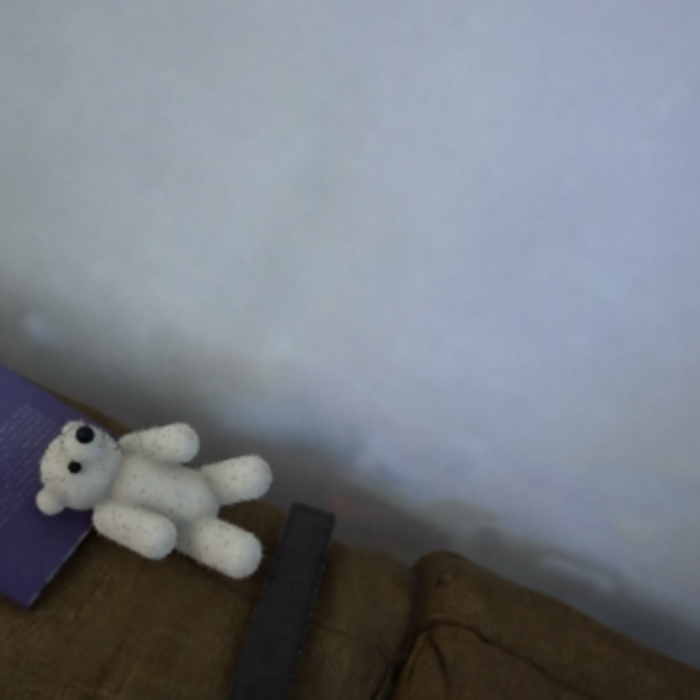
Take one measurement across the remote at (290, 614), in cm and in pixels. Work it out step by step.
Physical span: about 4.3 cm
Edge pixels: (256, 604), (309, 621)
Span in the image = sqrt((309 - 256)^2 + (621 - 604)^2) = 56 px
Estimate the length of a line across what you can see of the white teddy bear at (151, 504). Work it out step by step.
Physical span: about 10.4 cm
Edge pixels: (140, 553), (172, 422)
Span in the image = sqrt((172 - 140)^2 + (553 - 422)^2) = 135 px
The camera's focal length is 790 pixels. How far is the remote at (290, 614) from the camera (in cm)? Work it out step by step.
Depth = focal length * physical span / span in the image = 790 * 4.3 / 56 = 60.7 cm
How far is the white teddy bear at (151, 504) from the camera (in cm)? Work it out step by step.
Depth = focal length * physical span / span in the image = 790 * 10.4 / 135 = 60.9 cm
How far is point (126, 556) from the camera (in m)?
0.63
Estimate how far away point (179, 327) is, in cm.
76.4
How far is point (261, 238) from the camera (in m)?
0.68
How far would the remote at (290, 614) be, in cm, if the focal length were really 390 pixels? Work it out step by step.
Depth = focal length * physical span / span in the image = 390 * 4.3 / 56 = 29.9 cm
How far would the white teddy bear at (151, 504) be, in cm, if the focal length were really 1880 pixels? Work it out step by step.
Depth = focal length * physical span / span in the image = 1880 * 10.4 / 135 = 144.8 cm
